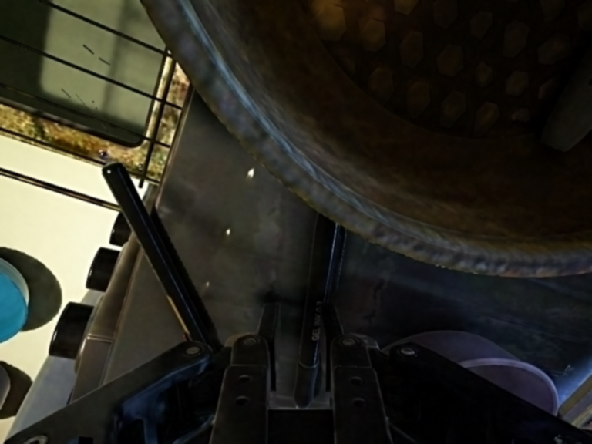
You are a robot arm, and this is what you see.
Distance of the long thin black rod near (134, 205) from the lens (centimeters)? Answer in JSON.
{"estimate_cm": 14.0}
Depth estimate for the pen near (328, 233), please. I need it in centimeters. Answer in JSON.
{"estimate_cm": 15.5}
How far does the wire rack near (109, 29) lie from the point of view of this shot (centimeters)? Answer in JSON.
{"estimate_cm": 21.4}
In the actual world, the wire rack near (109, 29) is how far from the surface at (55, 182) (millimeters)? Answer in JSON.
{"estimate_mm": 231}
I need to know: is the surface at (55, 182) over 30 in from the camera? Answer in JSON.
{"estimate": false}
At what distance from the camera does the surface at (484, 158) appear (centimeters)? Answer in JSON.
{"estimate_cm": 15.2}
